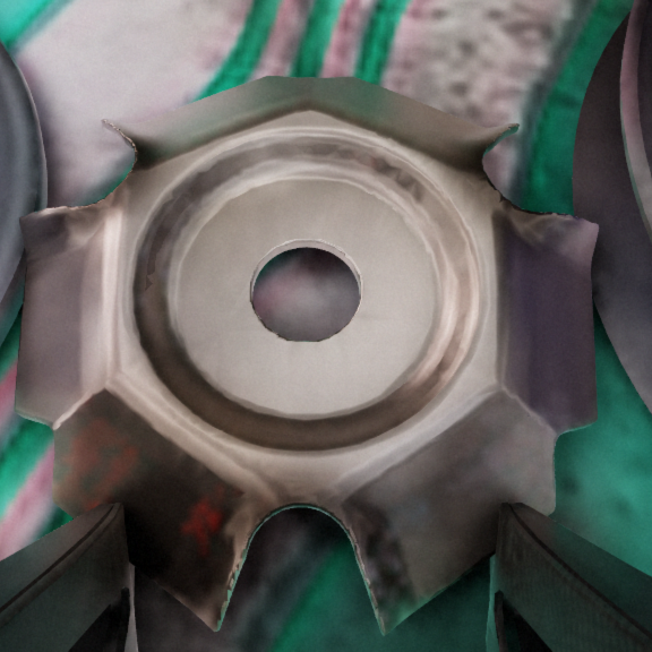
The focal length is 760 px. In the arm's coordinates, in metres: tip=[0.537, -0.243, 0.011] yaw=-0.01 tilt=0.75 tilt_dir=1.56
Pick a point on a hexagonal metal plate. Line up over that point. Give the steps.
Hexagonal metal plate: at (506, 344)
Where the gripper would land: (307, 548)
Offset right in the image: about 0.026 m
Offset up in the image: about 0.024 m
Image right, in the arm's axes = (cos(yaw), sin(yaw)) = (cos(-0.01), sin(-0.01)) = (1.000, -0.010)
Image up, in the arm's axes = (-sin(yaw), cos(yaw)) = (0.010, 1.000)
Move = offset right * image right + offset up * image up = 0.026 * (1.000, -0.010) + 0.024 * (0.010, 1.000) = (0.026, 0.024) m
Goal = tip + move = (0.537, -0.243) + (0.026, 0.024) = (0.563, -0.219) m
Length of the move = sqrt(0.026^2 + 0.024^2) = 0.035 m
Lined up before moving (within 0.02 m)? 0.035 >= 0.02, so no
